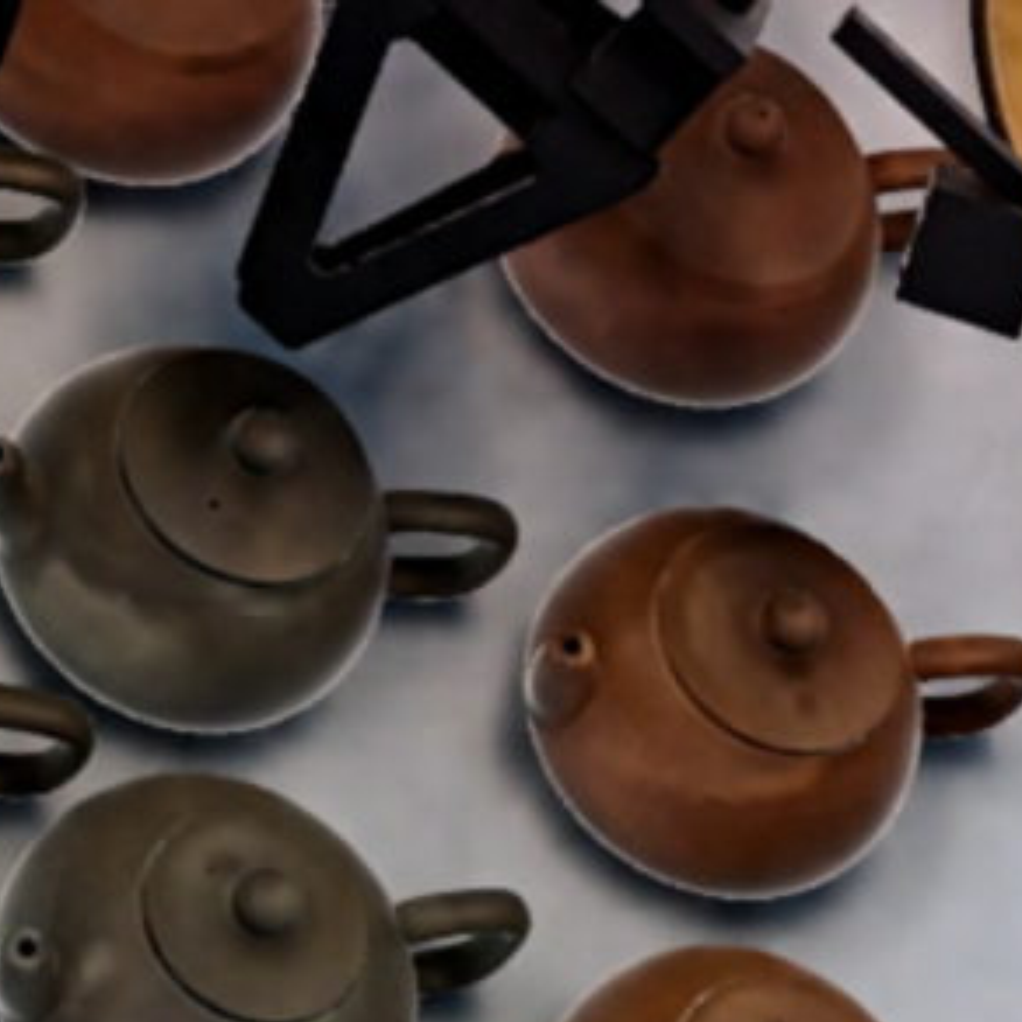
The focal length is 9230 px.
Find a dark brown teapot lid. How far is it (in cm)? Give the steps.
Pixel: (285, 911)
Opposite edges: (168, 833), (339, 1004)
Apparent size = √((339 − 168)² + (1004 − 833)²) = 242 px
True size ≈ 4.5 cm
Distance from the camera = focal length × true size ÷ apparent size = 9230 × 4.5 ÷ 242 = 171.6 cm
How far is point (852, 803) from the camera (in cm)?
178.7
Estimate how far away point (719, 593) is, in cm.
178.2
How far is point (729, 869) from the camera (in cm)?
178.3
